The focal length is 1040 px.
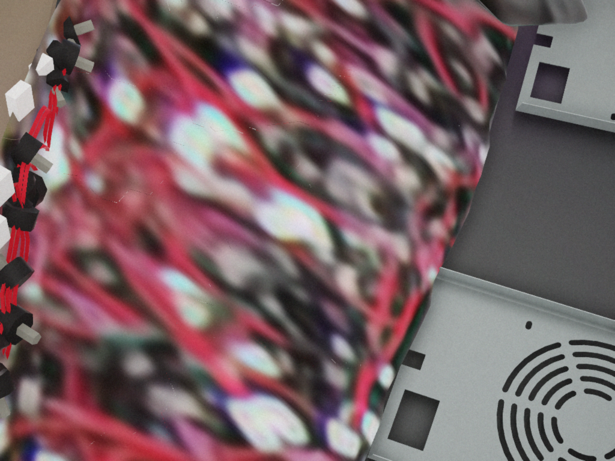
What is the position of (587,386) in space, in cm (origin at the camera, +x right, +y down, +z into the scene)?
(13.2, 7.4, 49.1)

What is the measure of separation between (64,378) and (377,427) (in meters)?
0.145

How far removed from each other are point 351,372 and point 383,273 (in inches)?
2.13

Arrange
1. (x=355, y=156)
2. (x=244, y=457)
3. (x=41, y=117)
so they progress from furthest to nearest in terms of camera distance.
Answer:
(x=355, y=156) > (x=41, y=117) > (x=244, y=457)

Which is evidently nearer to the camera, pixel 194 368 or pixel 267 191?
pixel 194 368

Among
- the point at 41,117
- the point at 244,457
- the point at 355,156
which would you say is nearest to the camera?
the point at 244,457

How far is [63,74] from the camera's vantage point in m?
0.521

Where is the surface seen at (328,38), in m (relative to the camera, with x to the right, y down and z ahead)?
(0.011, -0.106, 0.574)

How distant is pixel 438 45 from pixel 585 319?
17.5 centimetres

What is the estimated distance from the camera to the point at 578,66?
1.925 feet

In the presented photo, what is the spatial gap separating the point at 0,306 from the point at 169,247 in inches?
3.41

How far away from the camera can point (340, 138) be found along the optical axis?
53.7 cm

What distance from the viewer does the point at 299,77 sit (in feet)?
1.829

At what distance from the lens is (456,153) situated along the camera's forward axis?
1.768 ft

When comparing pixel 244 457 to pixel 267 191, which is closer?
pixel 244 457

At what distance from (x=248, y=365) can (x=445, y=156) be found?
15.3cm

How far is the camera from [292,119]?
21.38 inches

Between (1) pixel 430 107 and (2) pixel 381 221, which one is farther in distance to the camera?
(1) pixel 430 107

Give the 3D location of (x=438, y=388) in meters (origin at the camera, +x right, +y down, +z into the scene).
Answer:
(0.062, 0.075, 0.494)

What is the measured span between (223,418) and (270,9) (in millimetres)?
240

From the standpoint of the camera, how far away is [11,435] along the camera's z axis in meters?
0.451

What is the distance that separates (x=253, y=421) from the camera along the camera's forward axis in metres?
0.463

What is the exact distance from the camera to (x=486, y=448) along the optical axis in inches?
18.83
